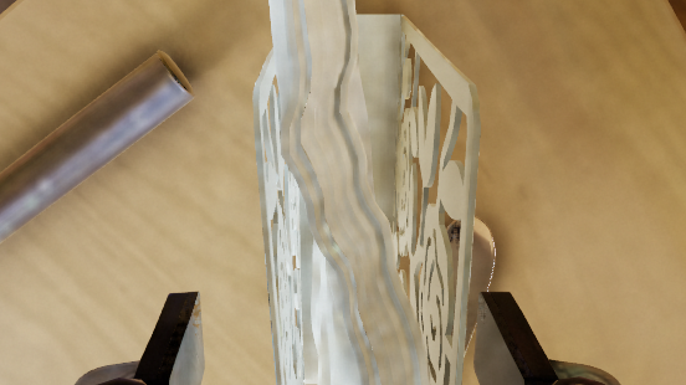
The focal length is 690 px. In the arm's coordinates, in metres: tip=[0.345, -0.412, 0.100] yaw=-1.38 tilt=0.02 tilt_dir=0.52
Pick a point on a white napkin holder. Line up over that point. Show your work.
White napkin holder: at (400, 206)
Where the gripper would land: (331, 184)
Offset right in the picture ≈ 0.024 m
Offset up in the picture ≈ 0.003 m
Picture right, in the arm's axes = (cos(yaw), sin(yaw)) = (cos(-1.38), sin(-1.38)) = (0.190, -0.982)
Picture up, in the arm's axes = (-sin(yaw), cos(yaw)) = (0.982, 0.190)
Move = offset right × picture right + offset up × picture up = 0.024 × (0.190, -0.982) + 0.003 × (0.982, 0.190) = (0.008, -0.023) m
Target = tip + move = (0.345, -0.412) + (0.008, -0.023) = (0.353, -0.435) m
Length of the move = √(0.008² + (-0.023)²) = 0.024 m
Lined up before moving (within 0.02 m)? 0.024 ≥ 0.02, so no
